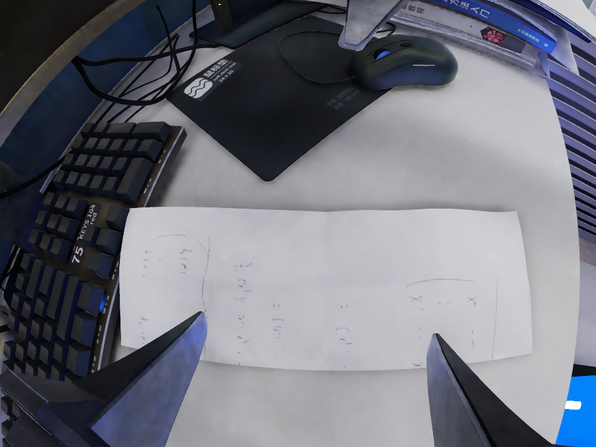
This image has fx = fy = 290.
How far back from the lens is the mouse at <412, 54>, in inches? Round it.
around 9 in
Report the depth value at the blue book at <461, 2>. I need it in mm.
around 243 mm
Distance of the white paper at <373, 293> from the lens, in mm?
around 173 mm
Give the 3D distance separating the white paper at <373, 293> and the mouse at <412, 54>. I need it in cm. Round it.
around 22 cm
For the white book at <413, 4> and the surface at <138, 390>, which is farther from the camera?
the white book at <413, 4>
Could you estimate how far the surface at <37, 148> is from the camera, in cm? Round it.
around 26 cm
